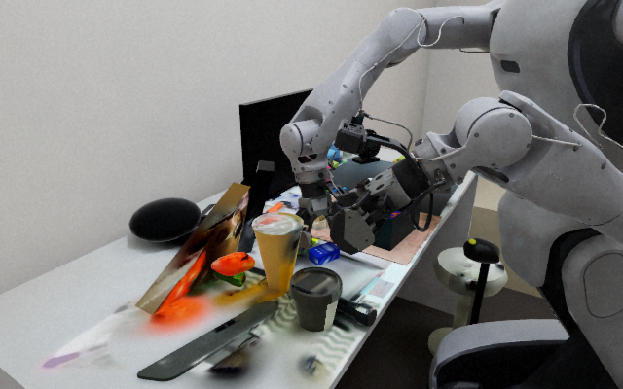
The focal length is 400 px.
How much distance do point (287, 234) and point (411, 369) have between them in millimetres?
1129

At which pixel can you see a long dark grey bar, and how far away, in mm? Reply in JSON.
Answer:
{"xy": [261, 312], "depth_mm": 760}

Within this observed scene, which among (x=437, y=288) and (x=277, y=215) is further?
(x=437, y=288)

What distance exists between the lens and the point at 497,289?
144.1 cm

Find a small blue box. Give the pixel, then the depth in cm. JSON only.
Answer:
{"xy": [330, 250], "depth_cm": 93.9}

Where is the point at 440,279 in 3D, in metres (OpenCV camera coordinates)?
(0.483, 0.319, 1.515)

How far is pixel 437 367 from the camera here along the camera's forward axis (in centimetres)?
120.3

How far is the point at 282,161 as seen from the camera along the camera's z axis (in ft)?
4.215

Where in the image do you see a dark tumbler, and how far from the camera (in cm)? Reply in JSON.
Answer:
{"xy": [318, 307], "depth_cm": 68.9}

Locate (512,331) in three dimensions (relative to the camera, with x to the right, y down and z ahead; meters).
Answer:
(0.630, 0.429, 1.268)

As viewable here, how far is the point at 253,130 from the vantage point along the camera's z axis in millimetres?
1127

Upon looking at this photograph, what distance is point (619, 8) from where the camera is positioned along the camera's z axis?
0.582 metres

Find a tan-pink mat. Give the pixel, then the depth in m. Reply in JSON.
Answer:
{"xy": [415, 241], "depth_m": 1.022}

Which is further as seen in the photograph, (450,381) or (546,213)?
(450,381)

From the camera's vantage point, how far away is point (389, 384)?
1.524m

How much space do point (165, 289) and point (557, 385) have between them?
42.00 inches

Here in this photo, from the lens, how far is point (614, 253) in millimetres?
774

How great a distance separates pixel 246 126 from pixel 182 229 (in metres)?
0.322

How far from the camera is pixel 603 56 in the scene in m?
0.622

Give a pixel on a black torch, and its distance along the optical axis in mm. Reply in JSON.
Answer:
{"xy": [348, 306], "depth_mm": 745}

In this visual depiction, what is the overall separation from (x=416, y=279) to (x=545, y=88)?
1.385m

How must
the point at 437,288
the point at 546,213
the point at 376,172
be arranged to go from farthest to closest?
the point at 437,288 → the point at 376,172 → the point at 546,213
